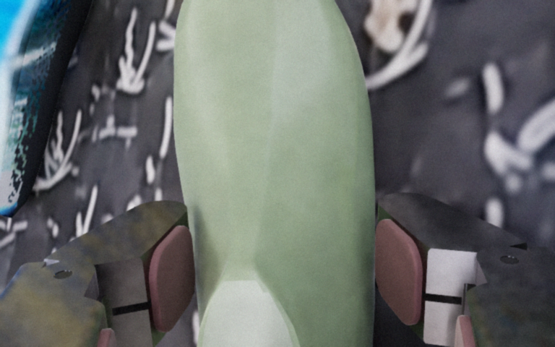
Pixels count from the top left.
Determine whether the spot at pixel (15, 252) is positioned at a distance of less than 65 cm from the camera. True or false? Answer: true
Ranking the spot at pixel (444, 175) and the spot at pixel (2, 163) by distance from the camera, which comes out farther? Answer: spot at pixel (2, 163)
Say the depth of the spot at pixel (437, 309). Answer in centimetres. Just the number. Answer: 18.0
